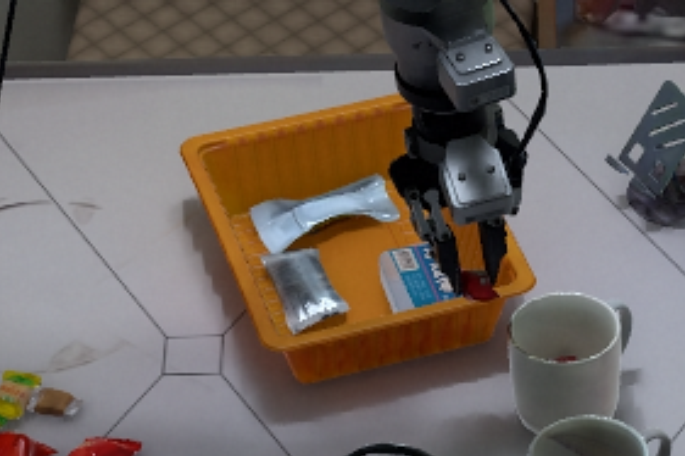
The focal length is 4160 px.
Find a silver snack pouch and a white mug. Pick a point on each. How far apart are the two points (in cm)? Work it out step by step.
Silver snack pouch: pixel (340, 203), depth ≈ 314.5 cm
White mug: pixel (527, 337), depth ≈ 296.5 cm
Difference in the image plane ≈ 16.8 cm
Depth difference = 314.5 − 296.5 = 18.0 cm
Straight-line distance = √(difference in the image plane² + depth difference²) = √(16.8² + 18.0²) = 24.6 cm
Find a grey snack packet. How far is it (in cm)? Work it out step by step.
Position in the image: (303, 301)
Edge pixels: (278, 295), (326, 273)
Apparent size = √((326 − 278)² + (295 − 273)²) = 53 px
True size ≈ 4.0 cm
Distance from the camera = focal length × true size / apparent size = 4160 × 4.0 / 53 = 314.0 cm
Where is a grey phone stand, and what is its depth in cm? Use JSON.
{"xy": [666, 196], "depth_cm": 315.2}
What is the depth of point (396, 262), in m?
3.07
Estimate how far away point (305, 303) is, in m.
3.06
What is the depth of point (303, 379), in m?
3.01
